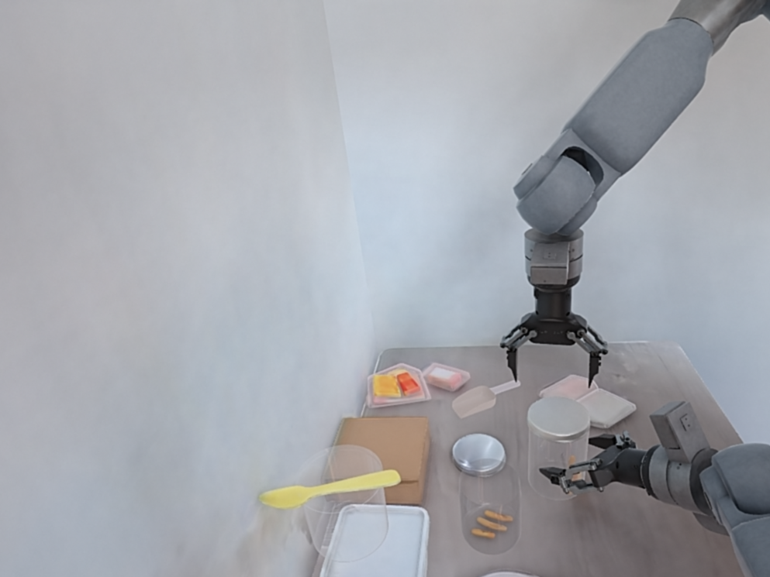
How wide does the clear jar near x=501, y=527 measure?
A) 0.086 metres B) 0.047 metres
A) 0.086 metres
What depth does the camera see the clear jar near x=501, y=527 at?
A) 2.587 metres B) 0.700 metres C) 1.346 metres D) 4.973 metres
B) 0.700 metres
For my depth test, please say which of the clear round tub near x=368, y=532 and the small pink pack near x=437, y=377 is the farther object.
A) the clear round tub B) the small pink pack
B) the small pink pack
Let me know the depth of the pale flat package near x=605, y=415.
A) 0.942 metres B) 0.095 metres C) 0.204 metres D) 0.439 metres
A) 0.942 metres
